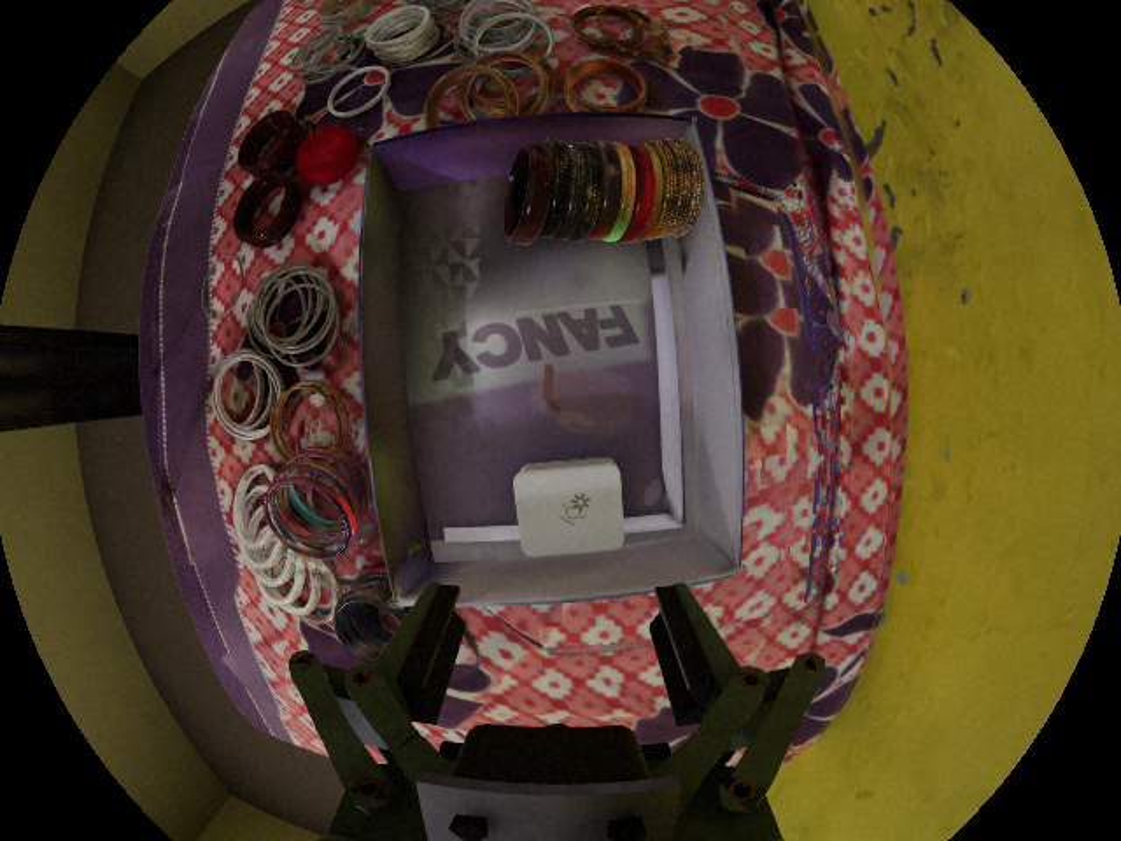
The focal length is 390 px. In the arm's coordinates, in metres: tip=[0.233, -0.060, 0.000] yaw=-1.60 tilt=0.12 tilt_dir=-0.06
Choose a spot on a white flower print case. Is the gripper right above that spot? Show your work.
White flower print case: pixel (575, 524)
Going straight down, the gripper lands at: (558, 523)
Gap right in the image ≈ 0.010 m
Gap up in the image ≈ -0.001 m
Image right, in the arm's axes = (cos(yaw), sin(yaw)) = (cos(-1.60), sin(-1.60)) = (-0.029, -1.000)
Image up, in the arm's axes = (-sin(yaw), cos(yaw)) = (1.000, -0.029)
Move = gap right * image right + gap up * image up = 0.010 * (-0.029, -1.000) + (-0.001) * (1.000, -0.029) = (-0.001, -0.010) m
Goal = tip + move = (0.233, -0.060) + (-0.001, -0.010) = (0.232, -0.070) m
Length of the move = sqrt((-0.001)^2 + (-0.010)^2) = 0.010 m
Lined up (within 0.02 m)? 0.010 < 0.02, so yes
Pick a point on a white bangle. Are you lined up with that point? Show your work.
White bangle: pixel (242, 487)
Going straight down, the gripper lands at: (558, 523)
Gap right in the image ≈ -0.271 m
Gap up in the image ≈ 0.004 m
Image right, in the arm's axes = (cos(yaw), sin(yaw)) = (cos(-1.60), sin(-1.60)) = (-0.029, -1.000)
Image up, in the arm's axes = (-sin(yaw), cos(yaw)) = (1.000, -0.029)
Move = gap right * image right + gap up * image up = -0.271 * (-0.029, -1.000) + 0.004 * (1.000, -0.029) = (0.012, 0.271) m
Goal = tip + move = (0.233, -0.060) + (0.012, 0.271) = (0.245, 0.211) m
Length of the move = sqrt(0.012^2 + 0.271^2) = 0.271 m
Lined up (within 0.02 m)? 0.271 >= 0.02, so no
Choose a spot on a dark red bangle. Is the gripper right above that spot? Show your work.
Dark red bangle: pixel (514, 214)
Going straight down, the gripper lands at: (558, 523)
Gap right in the image ≈ -0.030 m
Gap up in the image ≈ 0.201 m
Image right, in the arm's axes = (cos(yaw), sin(yaw)) = (cos(-1.60), sin(-1.60)) = (-0.029, -1.000)
Image up, in the arm's axes = (-sin(yaw), cos(yaw)) = (1.000, -0.029)
Move = gap right * image right + gap up * image up = -0.030 * (-0.029, -1.000) + 0.201 * (1.000, -0.029) = (0.202, 0.024) m
Goal = tip + move = (0.233, -0.060) + (0.202, 0.024) = (0.435, -0.036) m
Length of the move = sqrt(0.202^2 + 0.024^2) = 0.203 m
Lined up (within 0.02 m)? 0.203 >= 0.02, so no
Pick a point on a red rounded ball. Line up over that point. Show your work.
Red rounded ball: pixel (331, 146)
Going straight down, the gripper lands at: (558, 523)
Gap right in the image ≈ -0.169 m
Gap up in the image ≈ 0.269 m
Image right, in the arm's axes = (cos(yaw), sin(yaw)) = (cos(-1.60), sin(-1.60)) = (-0.029, -1.000)
Image up, in the arm's axes = (-sin(yaw), cos(yaw)) = (1.000, -0.029)
Move = gap right * image right + gap up * image up = -0.169 * (-0.029, -1.000) + 0.269 * (1.000, -0.029) = (0.274, 0.161) m
Goal = tip + move = (0.233, -0.060) + (0.274, 0.161) = (0.507, 0.101) m
Length of the move = sqrt(0.274^2 + 0.161^2) = 0.318 m
Lined up already (within 0.02 m)? 0.318 >= 0.02, so no
